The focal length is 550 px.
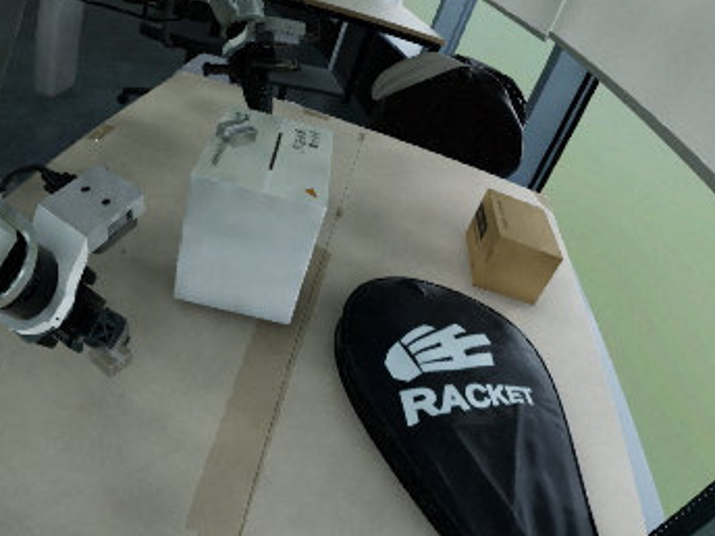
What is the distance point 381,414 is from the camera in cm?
46.2

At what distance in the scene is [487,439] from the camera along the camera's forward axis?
465mm

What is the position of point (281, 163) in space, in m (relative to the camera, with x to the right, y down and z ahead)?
(-0.072, -0.099, 0.513)

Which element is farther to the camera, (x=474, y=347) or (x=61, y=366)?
(x=474, y=347)

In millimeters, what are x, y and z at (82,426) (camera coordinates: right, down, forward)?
(-218, 123, 387)

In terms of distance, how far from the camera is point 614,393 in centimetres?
112.3

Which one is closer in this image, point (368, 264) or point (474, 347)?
point (474, 347)

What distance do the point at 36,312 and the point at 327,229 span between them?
1.489 feet

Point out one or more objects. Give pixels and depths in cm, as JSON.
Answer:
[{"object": "brown cardboard box", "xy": [499, 233], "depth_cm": 67.1}, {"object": "white box", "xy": [242, 200], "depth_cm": 46.6}, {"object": "black racket bag", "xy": [516, 493], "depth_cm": 42.7}]

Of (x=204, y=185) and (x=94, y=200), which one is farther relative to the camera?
(x=204, y=185)

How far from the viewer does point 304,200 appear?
1.547 feet

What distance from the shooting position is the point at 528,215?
74.7 cm

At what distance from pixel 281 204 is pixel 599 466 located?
41.8 cm

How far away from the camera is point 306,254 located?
0.501m

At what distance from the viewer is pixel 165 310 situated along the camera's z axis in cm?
51.5

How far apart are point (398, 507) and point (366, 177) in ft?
1.841

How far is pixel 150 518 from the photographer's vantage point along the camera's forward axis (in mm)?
350

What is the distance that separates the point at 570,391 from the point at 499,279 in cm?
17.5
